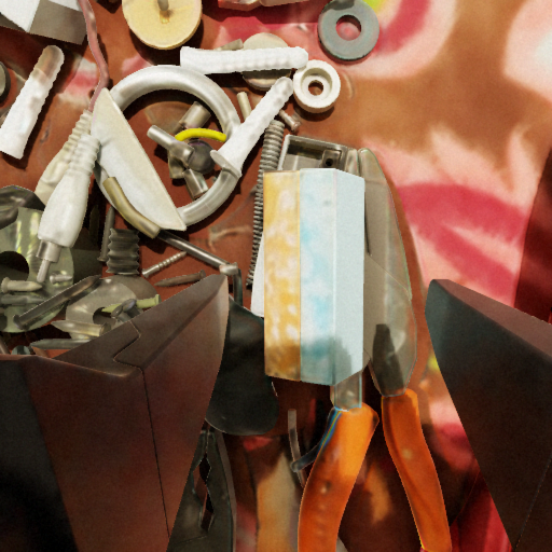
Judging by eye, pixel (x=86, y=123) is 15 cm from the camera.
In camera coordinates, pixel (x=67, y=205) has a depth of 14 cm.
The distance from the camera to the metal fitting near (x=177, y=153) comes out to 15 cm.
In the real scene, pixel (x=402, y=19) and the white semicircular plate near (x=143, y=180) are separated by 11 cm, point to point.
The depth at the white phono plug near (x=73, y=197) is 14 cm.
